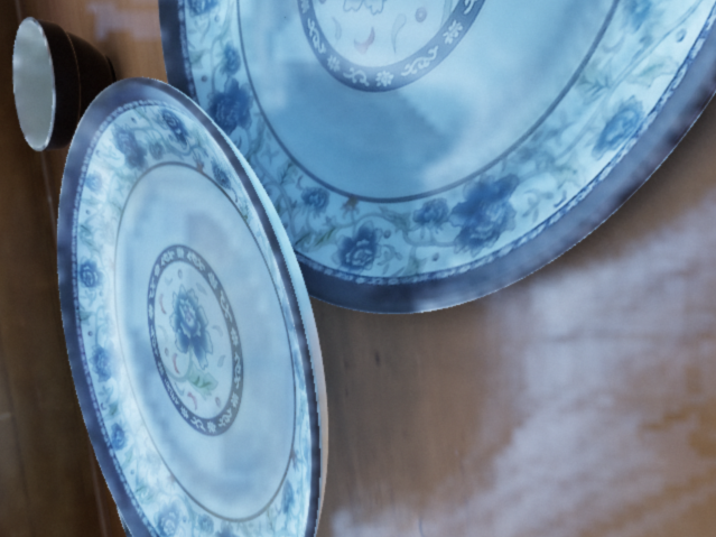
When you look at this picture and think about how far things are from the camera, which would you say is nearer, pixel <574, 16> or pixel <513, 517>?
Looks like pixel <574, 16>.
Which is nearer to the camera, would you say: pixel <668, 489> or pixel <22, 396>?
Pixel <668, 489> sits closer.
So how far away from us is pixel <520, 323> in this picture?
136 millimetres.
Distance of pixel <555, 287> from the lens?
Close to 129 millimetres.
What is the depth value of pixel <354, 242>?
It's about 154 millimetres away.
